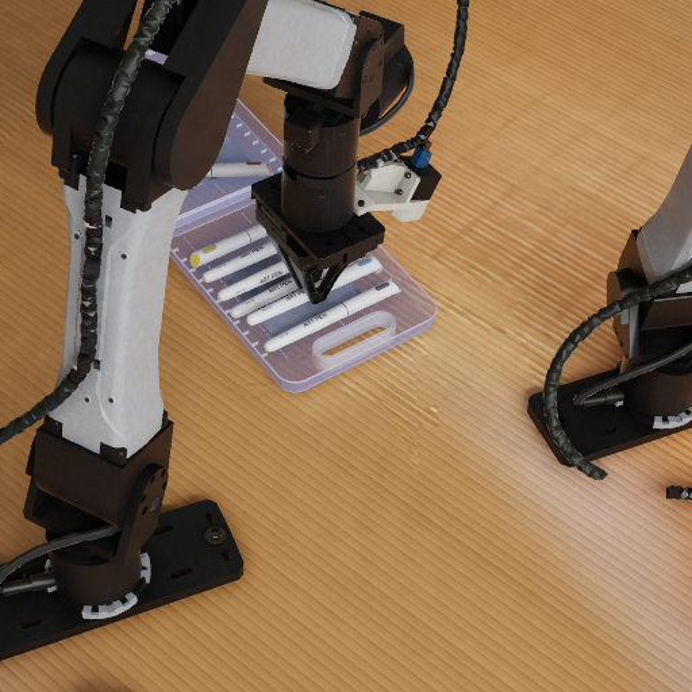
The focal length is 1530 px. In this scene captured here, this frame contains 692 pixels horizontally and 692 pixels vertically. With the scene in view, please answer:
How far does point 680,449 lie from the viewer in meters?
1.193

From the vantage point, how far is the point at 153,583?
1081mm

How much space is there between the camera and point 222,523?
1117mm

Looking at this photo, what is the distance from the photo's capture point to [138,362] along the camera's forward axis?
953 mm

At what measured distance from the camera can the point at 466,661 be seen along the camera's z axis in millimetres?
1060

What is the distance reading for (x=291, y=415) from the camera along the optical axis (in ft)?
3.941

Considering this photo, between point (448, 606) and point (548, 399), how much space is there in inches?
6.72

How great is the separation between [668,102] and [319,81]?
56.5cm

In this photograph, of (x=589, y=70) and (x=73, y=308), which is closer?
(x=73, y=308)

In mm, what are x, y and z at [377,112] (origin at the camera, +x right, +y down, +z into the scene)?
(24, -177, 1159)

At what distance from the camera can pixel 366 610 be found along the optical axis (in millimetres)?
1085

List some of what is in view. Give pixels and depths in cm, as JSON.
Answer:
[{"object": "marker", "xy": [283, 306], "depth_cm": 125.0}]

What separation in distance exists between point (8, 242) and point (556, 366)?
49.7 centimetres

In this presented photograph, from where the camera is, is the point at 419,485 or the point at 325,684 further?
the point at 419,485

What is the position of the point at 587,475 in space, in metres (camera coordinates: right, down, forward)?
(0.180, 0.097, 1.141)

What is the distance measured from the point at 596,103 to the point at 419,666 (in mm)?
649

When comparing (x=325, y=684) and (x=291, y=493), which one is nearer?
(x=325, y=684)

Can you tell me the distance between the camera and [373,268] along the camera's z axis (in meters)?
1.288
